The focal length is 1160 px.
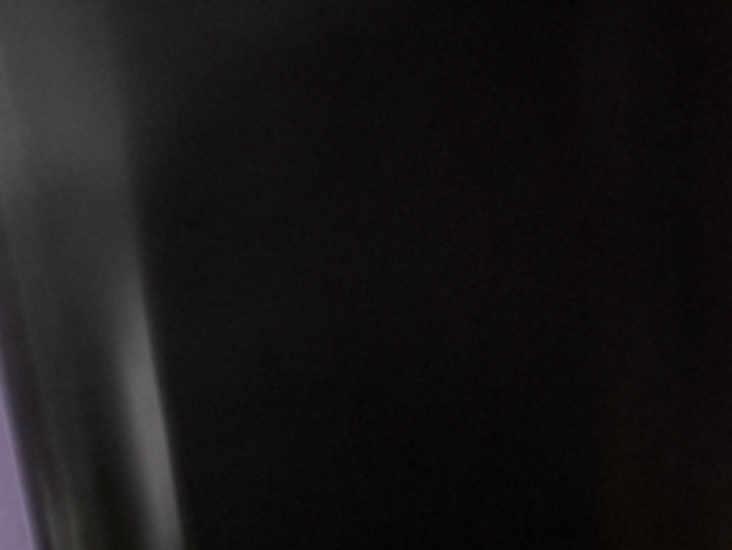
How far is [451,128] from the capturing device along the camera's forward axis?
0.189ft

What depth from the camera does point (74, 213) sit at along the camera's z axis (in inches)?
2.39

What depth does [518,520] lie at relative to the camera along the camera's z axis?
0.06 m

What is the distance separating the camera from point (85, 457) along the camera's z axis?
66 millimetres

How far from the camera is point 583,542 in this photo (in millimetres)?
64

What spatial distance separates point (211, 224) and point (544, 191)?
0.02 meters

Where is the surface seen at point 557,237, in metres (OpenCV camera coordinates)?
(0.010, -0.002, 0.059)

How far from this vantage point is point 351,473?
0.210 feet

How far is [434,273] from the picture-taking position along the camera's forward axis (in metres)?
0.06

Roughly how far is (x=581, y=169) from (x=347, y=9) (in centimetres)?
1.4

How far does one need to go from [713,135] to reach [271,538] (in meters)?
0.03

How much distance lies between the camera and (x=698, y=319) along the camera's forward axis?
6.1cm

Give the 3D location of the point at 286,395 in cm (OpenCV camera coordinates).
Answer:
(-0.4, 0.6, 6.3)

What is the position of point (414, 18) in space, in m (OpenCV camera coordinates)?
(0.002, -0.012, 0.056)

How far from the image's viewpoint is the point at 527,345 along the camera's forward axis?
0.200ft
